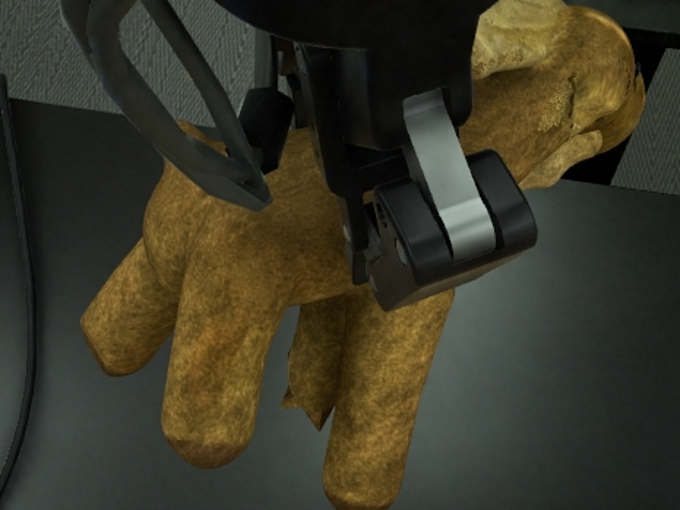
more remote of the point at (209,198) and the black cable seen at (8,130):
The black cable seen at (8,130).
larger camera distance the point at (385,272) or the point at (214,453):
The point at (214,453).
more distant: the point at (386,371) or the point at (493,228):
The point at (386,371).
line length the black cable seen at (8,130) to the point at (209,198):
22 inches.
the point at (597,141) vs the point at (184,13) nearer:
The point at (597,141).
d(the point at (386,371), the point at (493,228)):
5 inches.
